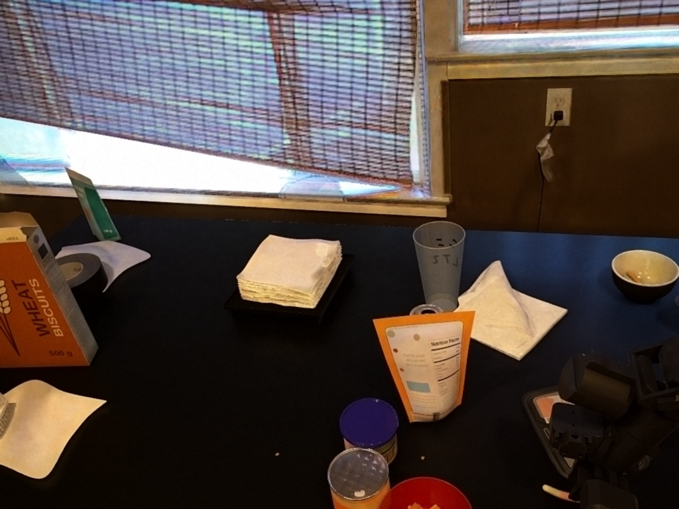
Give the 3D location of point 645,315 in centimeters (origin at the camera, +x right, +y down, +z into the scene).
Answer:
(55.6, 11.0, 109.2)

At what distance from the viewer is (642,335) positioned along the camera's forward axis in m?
1.050

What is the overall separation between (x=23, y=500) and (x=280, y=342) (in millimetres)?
487

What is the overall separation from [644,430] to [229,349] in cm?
73.7

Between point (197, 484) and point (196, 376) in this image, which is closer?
point (197, 484)

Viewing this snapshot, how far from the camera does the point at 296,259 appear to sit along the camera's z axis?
1247 mm

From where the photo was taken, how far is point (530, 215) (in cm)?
200.3

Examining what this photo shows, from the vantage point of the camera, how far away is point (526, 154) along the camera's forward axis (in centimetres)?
188.9

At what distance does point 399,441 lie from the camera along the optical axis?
92.7cm

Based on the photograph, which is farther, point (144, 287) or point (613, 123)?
point (613, 123)

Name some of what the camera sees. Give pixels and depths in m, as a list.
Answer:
- black napkin holder (255, 310): 1.192 m
- small bowl (642, 264): 1.153 m
- tall cup (430, 241): 1.140 m
- white napkin (34, 429): 1.045 m
- pouch (433, 348): 0.892 m

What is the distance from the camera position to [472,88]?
1.823 m

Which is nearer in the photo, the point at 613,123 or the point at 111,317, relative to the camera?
the point at 111,317

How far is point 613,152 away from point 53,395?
162.1 centimetres

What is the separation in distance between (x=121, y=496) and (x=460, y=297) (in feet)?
2.243

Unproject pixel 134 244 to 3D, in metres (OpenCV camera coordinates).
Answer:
(-0.529, -0.026, 1.551)

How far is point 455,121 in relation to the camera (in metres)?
1.897

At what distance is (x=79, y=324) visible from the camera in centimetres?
115.5
